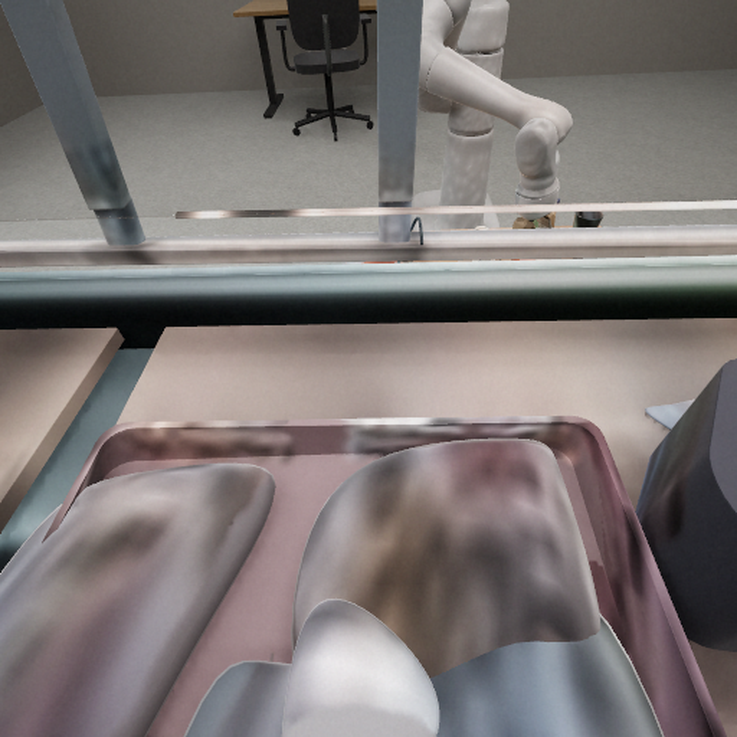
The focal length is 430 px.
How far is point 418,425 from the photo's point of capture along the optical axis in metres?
0.435

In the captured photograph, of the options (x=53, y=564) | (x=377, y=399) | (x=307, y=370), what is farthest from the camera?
(x=307, y=370)

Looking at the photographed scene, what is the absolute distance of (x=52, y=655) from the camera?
30.3cm

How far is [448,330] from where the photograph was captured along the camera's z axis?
605 mm

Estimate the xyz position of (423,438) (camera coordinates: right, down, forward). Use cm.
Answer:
(5.9, 7.4, 45.2)

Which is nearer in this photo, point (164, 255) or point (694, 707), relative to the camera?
point (694, 707)

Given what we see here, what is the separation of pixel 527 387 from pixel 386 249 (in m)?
0.255

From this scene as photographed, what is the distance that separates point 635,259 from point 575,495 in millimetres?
339

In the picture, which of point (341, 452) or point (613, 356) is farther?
point (613, 356)

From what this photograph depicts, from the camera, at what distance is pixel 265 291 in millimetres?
599

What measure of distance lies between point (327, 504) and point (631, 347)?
45.1cm

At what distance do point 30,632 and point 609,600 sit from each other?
45.3 centimetres

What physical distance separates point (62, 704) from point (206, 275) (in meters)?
0.462

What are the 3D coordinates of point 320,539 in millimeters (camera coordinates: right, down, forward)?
(-41, 146, 364)

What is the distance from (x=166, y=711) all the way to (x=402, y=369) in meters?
0.401

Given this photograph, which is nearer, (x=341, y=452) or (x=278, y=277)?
(x=341, y=452)

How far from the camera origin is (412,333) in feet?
1.982

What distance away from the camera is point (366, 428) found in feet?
1.444

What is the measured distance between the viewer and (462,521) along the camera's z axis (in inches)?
14.06

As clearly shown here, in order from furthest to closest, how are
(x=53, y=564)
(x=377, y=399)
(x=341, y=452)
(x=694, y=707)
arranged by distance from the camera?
(x=377, y=399)
(x=341, y=452)
(x=53, y=564)
(x=694, y=707)

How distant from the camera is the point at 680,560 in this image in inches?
12.57

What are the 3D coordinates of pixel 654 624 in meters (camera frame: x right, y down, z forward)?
(0.211, 0.189, 0.314)

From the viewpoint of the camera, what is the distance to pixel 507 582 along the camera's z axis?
32.4cm
